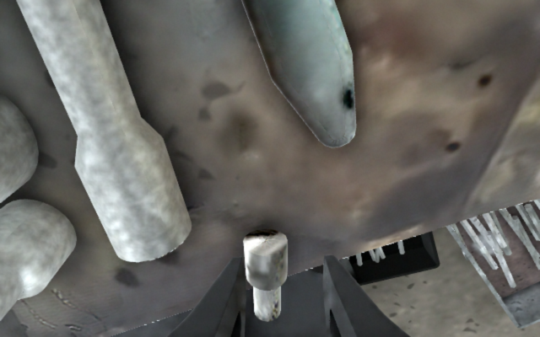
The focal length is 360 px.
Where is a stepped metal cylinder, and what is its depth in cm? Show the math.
Pixel: (260, 267)
Edge pixels: (246, 275), (286, 275)
Size in pixels = 286 - 246 = 40 px
Actual size: about 1.3 cm
Distance = focal length * actual size / size in pixels = 360 * 1.3 / 40 = 11.7 cm
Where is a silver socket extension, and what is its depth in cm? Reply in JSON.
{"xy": [99, 112], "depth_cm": 8.2}
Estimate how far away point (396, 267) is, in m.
0.74
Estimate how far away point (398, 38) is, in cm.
9.2
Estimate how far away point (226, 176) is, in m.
0.11
